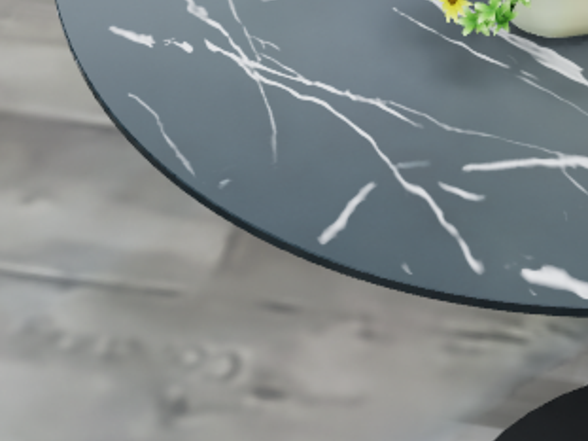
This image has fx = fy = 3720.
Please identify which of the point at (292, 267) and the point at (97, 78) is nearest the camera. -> The nearer one is the point at (97, 78).
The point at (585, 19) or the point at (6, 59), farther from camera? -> The more distant is the point at (6, 59).
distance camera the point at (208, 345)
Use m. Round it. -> Around 3.2m.
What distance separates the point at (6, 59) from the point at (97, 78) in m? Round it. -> The distance is about 1.1m.
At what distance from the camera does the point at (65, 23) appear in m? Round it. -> Around 2.5m.
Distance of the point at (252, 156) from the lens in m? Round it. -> Roughly 2.3m.
